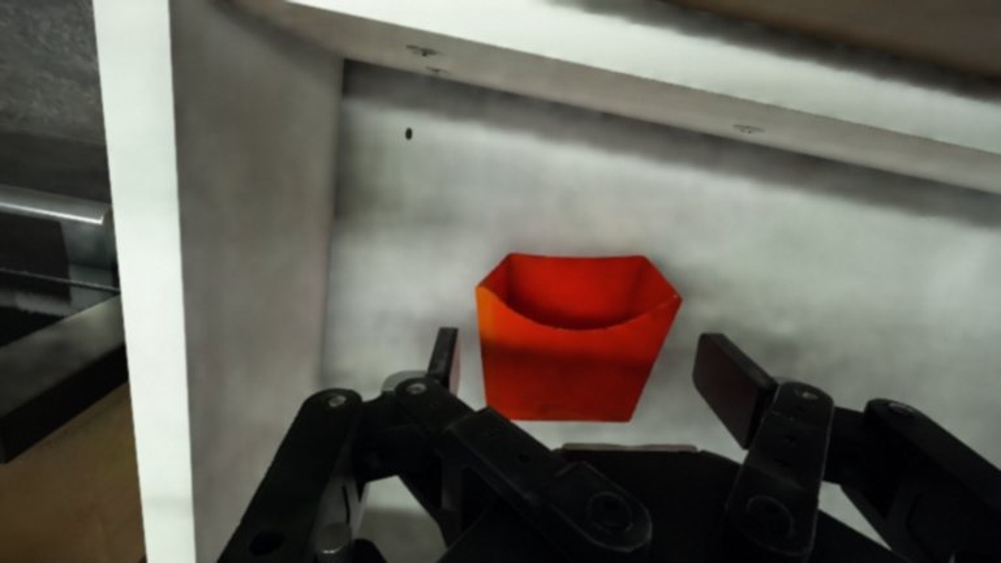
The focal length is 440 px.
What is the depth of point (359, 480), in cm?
10.5
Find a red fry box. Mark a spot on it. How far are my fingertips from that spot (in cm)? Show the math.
Where the fingertips would meet: pixel (572, 335), depth: about 17.0 cm
Red fry box: pixel (532, 312), depth: about 19.3 cm
Forward = object depth - fingertip depth = 19.3 - 17.0 = 2.3 cm
Right of the fingertips: about -1.4 cm
Down from the fingertips: about -0.7 cm
Distance = sqrt(forward^2 + right^2 + down^2) = sqrt(2.3^2 + (-1.4)^2 + (-0.7)^2) = 2.8 cm
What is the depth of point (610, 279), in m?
0.188
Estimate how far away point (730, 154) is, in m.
0.175
